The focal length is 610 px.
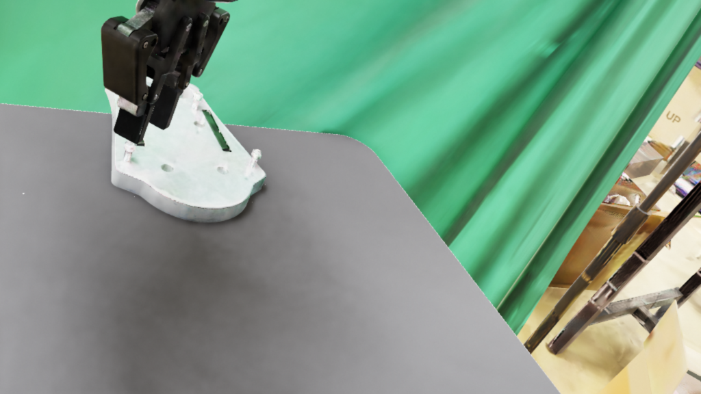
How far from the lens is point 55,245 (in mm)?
592

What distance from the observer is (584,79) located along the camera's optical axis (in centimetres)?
93.0

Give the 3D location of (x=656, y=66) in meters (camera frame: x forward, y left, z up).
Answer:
(0.865, -0.431, 0.184)

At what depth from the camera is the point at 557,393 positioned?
0.727m

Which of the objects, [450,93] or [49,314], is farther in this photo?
[450,93]

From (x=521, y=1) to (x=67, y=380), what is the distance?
0.743m

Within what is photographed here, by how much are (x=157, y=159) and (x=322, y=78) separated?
1.076 feet

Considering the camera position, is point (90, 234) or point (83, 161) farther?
point (83, 161)

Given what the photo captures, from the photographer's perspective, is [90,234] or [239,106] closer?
[90,234]

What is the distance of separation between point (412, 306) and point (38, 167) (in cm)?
45.2

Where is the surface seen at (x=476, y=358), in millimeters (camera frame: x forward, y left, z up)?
(717, -148, -189)

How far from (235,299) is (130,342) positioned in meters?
0.120

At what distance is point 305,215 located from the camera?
0.799 m

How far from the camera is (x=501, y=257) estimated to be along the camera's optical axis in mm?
1048

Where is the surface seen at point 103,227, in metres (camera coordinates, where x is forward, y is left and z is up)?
(0.637, 0.257, -0.032)

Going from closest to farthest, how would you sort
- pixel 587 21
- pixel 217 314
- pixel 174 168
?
1. pixel 217 314
2. pixel 174 168
3. pixel 587 21

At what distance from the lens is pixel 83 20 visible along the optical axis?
2.981 feet

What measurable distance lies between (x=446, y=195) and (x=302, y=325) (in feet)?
1.759

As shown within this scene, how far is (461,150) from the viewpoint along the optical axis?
1043 millimetres

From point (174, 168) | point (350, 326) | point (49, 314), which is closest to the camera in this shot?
point (49, 314)

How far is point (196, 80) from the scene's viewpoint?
3.071 feet

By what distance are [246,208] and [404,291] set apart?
22.3 centimetres

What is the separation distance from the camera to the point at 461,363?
0.699 m
